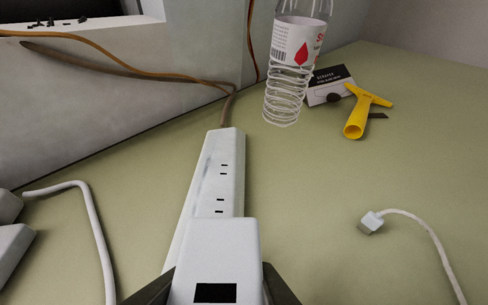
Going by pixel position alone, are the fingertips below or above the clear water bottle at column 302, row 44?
Below

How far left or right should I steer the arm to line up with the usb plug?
Right: 13.1 cm

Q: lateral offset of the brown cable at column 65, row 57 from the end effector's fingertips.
Left: 17.2 cm

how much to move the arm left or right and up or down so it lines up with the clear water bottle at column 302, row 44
Right: 7.6 cm, up: 15.5 cm

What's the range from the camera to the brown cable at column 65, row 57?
Around 19.2 cm

